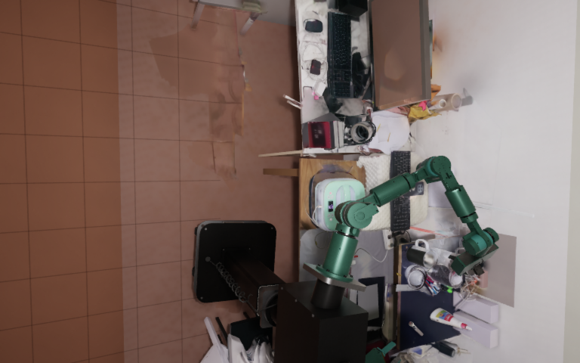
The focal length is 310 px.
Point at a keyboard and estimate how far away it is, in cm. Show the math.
Location: (338, 52)
Edges: (338, 12), (341, 98)
Apparent span = √((341 − 338)² + (98 − 12)²) = 86 px
Actual span ≈ 44.0 cm
Distance from the camera = focal length × actual span ÷ apparent span = 310 × 44.0 ÷ 86 = 158.6 cm
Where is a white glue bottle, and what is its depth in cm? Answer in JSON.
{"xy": [438, 315], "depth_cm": 154.5}
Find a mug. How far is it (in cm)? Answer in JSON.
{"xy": [415, 258], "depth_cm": 143.8}
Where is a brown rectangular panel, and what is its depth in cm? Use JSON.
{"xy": [405, 30], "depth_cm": 133.8}
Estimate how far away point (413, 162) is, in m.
1.757
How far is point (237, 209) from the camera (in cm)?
225.9
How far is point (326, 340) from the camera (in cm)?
83.8
